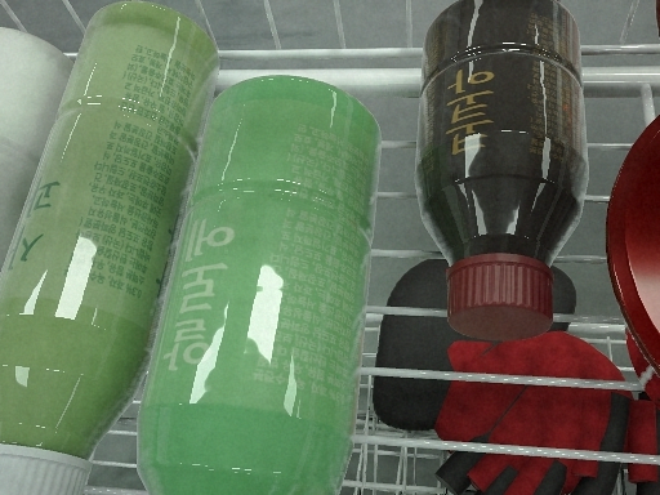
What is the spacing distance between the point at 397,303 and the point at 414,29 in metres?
0.426

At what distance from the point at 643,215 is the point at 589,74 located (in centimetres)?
12.2

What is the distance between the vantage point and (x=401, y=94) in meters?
0.295

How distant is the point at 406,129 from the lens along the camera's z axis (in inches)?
29.09

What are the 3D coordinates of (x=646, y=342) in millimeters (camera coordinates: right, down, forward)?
(75, 22, 165)

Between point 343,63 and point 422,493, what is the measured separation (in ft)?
1.634

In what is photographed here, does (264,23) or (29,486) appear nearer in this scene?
(29,486)

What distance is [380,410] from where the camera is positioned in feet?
1.525

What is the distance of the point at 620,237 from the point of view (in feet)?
0.580

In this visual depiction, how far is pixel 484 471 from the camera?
16.93 inches

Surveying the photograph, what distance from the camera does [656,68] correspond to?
10.93 inches

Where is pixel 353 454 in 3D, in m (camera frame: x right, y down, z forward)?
(0.020, 0.176, 0.592)

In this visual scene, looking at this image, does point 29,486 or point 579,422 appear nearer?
point 29,486

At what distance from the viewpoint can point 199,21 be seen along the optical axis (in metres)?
0.852

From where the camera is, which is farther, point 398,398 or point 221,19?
point 221,19

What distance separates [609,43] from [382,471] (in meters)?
0.514

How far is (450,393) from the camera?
457mm
